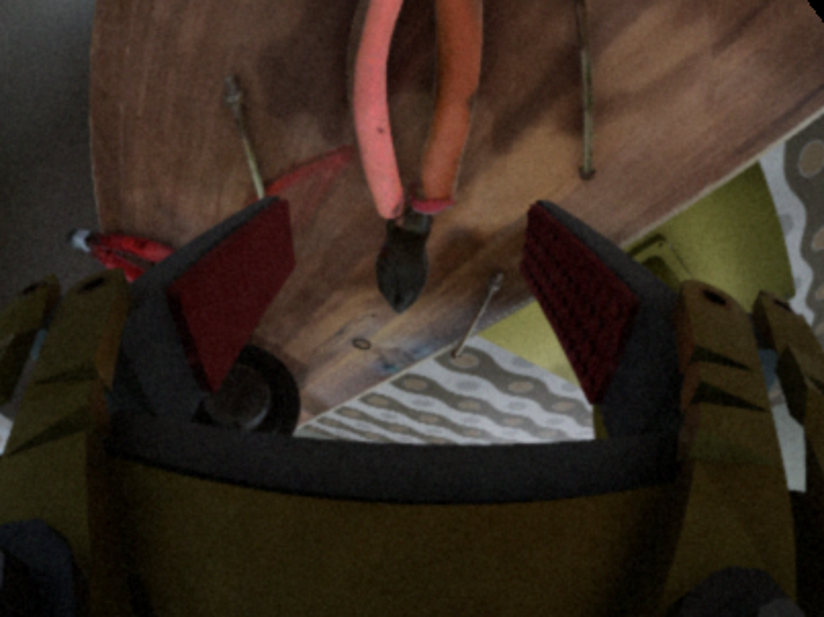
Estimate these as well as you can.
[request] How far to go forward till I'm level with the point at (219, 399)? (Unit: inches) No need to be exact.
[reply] 4 in
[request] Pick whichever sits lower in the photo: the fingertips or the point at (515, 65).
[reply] the fingertips
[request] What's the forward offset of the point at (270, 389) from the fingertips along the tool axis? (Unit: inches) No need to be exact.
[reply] 5 in
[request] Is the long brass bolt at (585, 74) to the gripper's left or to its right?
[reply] right
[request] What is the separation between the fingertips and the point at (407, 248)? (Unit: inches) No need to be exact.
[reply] 4 in
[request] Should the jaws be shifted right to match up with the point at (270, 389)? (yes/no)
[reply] no
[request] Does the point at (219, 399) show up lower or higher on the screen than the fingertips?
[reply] lower
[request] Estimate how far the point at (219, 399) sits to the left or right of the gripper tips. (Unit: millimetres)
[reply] left by 163 mm
